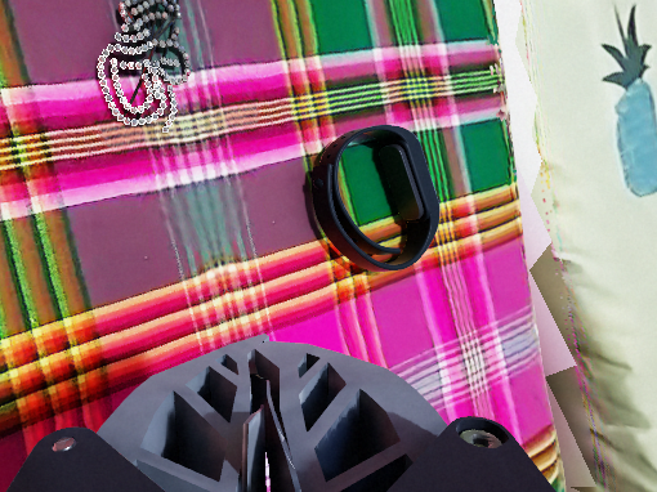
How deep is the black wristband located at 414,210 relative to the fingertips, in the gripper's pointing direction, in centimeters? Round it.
12
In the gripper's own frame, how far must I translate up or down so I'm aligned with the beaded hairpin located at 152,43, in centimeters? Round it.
up 8
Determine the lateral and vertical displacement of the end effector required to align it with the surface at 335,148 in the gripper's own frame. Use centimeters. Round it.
right 3 / up 4
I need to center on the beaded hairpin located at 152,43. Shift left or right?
left
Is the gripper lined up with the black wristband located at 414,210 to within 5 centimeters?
No
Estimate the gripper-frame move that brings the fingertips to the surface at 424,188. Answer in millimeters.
right 76 / up 22 / forward 120
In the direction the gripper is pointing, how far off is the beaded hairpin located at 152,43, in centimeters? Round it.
10
